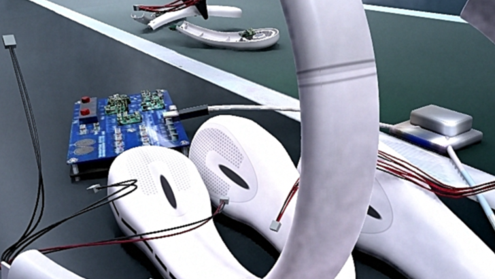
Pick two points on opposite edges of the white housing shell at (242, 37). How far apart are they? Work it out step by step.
Real size ≈ 16.7 cm
Opposite edges: (179, 32), (278, 41)
Apparent size = √((278 - 179)² + (41 - 32)²) = 99 px
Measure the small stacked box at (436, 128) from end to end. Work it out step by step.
Real size ≈ 6.2 cm
Opposite edges: (407, 120), (478, 141)
Apparent size = √((478 - 407)² + (141 - 120)²) = 74 px
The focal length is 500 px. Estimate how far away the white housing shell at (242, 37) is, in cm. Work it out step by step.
Depth = focal length · real size / apparent size = 500 · 16.7 / 99 = 84.3 cm
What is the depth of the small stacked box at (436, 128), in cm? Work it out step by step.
Depth = focal length · real size / apparent size = 500 · 6.2 / 74 = 41.9 cm
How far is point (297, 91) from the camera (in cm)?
58.6
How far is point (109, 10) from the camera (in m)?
1.301
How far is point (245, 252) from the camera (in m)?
0.308
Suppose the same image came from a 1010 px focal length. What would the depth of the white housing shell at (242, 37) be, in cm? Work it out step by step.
Depth = focal length · real size / apparent size = 1010 · 16.7 / 99 = 170.4 cm
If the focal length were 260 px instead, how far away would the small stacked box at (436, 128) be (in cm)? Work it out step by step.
Depth = focal length · real size / apparent size = 260 · 6.2 / 74 = 21.8 cm
